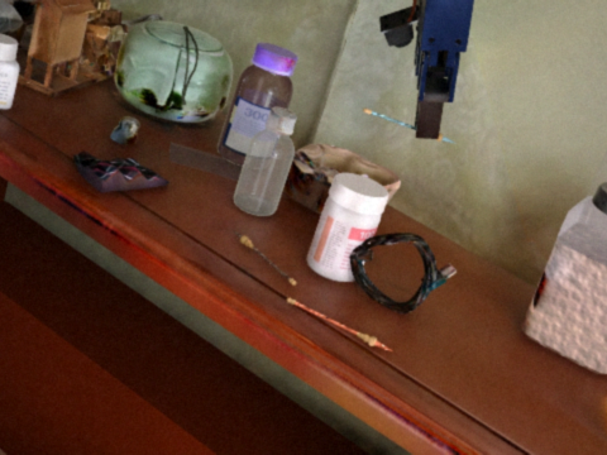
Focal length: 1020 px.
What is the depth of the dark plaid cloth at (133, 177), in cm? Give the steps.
Real size ≈ 9.0 cm
Edge pixels: (77, 169), (168, 183)
Size in the image = √((168 - 77)² + (183 - 169)²) = 92 px
Distance = focal length · real size / size in the image = 1020 · 9.0 / 92 = 99.8 cm
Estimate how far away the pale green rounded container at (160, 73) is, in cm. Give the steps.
Real size ≈ 13.4 cm
Edge pixels: (116, 60), (228, 94)
Size in the image = √((228 - 116)² + (94 - 60)²) = 117 px
Distance = focal length · real size / size in the image = 1020 · 13.4 / 117 = 116.8 cm
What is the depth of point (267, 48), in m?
1.106
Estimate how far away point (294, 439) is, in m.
1.234
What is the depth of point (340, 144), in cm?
125.0
